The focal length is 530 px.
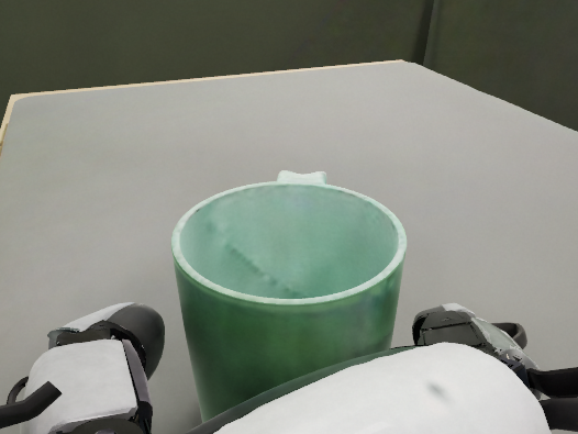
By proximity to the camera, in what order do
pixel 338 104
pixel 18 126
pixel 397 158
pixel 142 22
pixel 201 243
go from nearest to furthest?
pixel 201 243, pixel 397 158, pixel 18 126, pixel 338 104, pixel 142 22

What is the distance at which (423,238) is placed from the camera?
0.385 metres

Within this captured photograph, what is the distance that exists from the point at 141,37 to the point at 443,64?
1.995 ft

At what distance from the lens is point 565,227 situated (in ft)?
1.307

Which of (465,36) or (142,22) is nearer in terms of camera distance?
(142,22)

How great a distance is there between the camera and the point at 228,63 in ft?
3.267

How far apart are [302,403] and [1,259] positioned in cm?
33.8

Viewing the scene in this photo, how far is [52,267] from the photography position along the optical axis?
35.5 cm

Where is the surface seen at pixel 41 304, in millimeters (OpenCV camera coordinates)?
(-150, 53, 320)

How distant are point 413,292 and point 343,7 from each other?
827 millimetres

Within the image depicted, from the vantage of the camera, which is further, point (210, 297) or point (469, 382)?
point (210, 297)

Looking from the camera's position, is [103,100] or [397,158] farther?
[103,100]

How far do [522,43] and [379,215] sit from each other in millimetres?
828

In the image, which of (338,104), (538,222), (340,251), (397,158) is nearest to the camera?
(340,251)

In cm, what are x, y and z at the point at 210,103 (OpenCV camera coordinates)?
(-9.9, -14.2, 66.8)

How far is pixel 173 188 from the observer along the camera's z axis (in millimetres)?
459

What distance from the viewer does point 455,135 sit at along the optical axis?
57.0 cm

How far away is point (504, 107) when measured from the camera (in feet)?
2.157

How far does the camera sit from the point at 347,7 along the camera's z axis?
1025mm

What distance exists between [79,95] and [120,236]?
0.387 metres

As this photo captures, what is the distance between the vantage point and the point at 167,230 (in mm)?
397

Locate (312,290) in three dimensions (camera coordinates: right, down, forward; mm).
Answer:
(11, 36, 253)

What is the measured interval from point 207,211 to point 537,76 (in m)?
0.830
